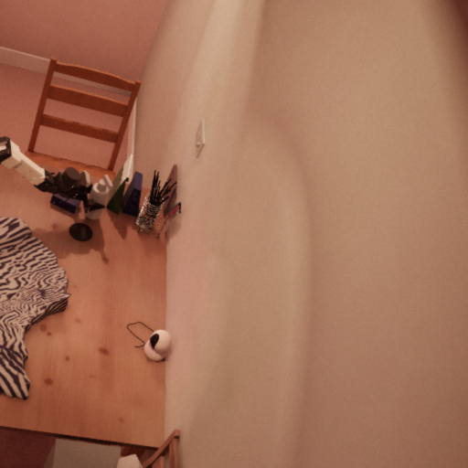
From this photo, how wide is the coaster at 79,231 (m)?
Around 0.09 meters
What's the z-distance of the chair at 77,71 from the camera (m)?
Around 3.72 meters
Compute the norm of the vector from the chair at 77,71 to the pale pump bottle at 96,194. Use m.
Around 0.75 meters
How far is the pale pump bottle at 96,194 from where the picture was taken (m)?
Around 3.24 meters
